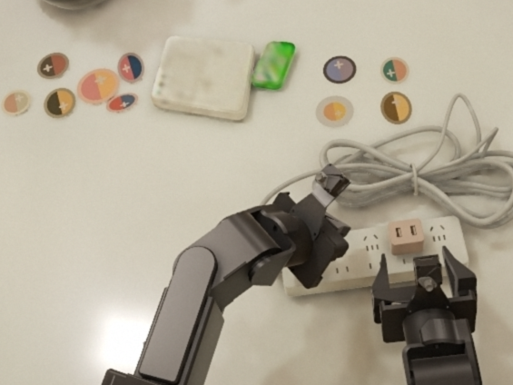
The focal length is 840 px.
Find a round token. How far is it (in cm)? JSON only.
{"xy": [104, 81], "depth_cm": 131.6}
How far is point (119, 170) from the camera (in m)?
1.23
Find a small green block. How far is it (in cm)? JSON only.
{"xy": [273, 58], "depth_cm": 124.9}
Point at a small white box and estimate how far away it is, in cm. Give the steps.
Location: (217, 91)
Edges: (158, 68), (251, 83)
Span in pixels = √((251 − 158)² + (83 − 68)²) = 94 px
Real span ≈ 14.8 cm
Distance = focal length × real span ÷ span in pixels = 840 × 14.8 ÷ 94 = 132.3 cm
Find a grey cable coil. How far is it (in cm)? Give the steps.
Location: (453, 168)
Edges: (352, 206), (503, 150)
Span in pixels = √((503 − 352)² + (206 − 150)²) = 161 px
Real span ≈ 20.2 cm
Distance = focal length × real span ÷ span in pixels = 840 × 20.2 ÷ 161 = 105.4 cm
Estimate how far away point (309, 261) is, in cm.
95.6
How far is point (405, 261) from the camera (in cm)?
103.6
